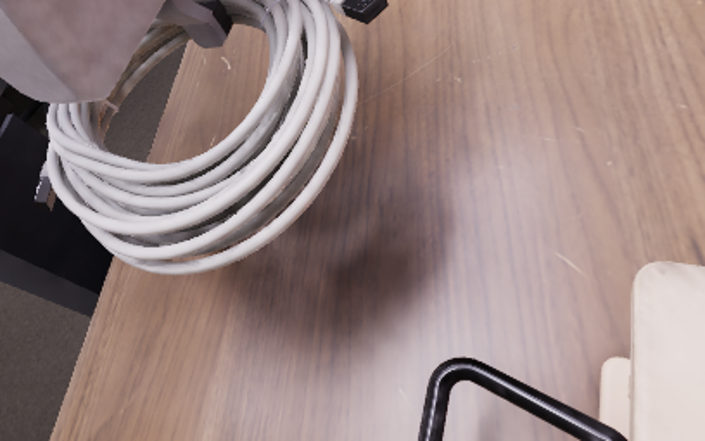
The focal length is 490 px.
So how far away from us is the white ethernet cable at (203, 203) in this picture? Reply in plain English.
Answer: I'd estimate 17.2 cm.
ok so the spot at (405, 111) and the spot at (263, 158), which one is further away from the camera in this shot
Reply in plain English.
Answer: It's the spot at (405, 111).
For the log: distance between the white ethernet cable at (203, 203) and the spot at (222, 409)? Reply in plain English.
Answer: About 14.3 cm apart.
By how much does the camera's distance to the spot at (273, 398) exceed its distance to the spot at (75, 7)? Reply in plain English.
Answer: About 12.2 cm further away.
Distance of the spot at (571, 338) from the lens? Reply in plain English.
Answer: 23.7 cm or so.
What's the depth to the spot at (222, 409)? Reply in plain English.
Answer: About 26.6 cm from the camera.
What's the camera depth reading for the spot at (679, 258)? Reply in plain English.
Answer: 23.9 cm from the camera.
